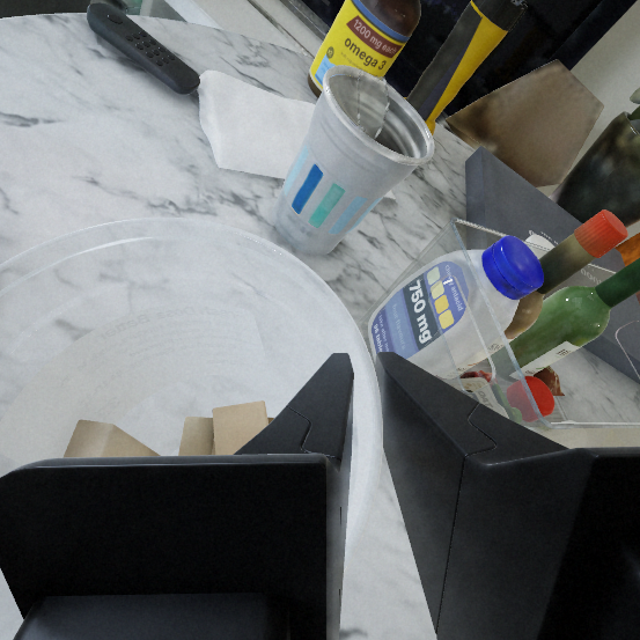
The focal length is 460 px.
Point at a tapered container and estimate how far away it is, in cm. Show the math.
Location: (332, 167)
Opposite edges: (272, 213), (400, 94)
Span in pixels = sqrt((400 - 272)^2 + (213 - 94)^2) = 175 px
True span ≈ 14.1 cm
Distance from the camera = focal length * true span / span in pixels = 460 * 14.1 / 175 = 37.1 cm
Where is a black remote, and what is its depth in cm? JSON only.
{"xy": [156, 64], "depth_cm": 42.5}
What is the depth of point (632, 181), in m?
0.801
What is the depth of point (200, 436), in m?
0.215
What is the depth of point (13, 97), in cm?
34.1
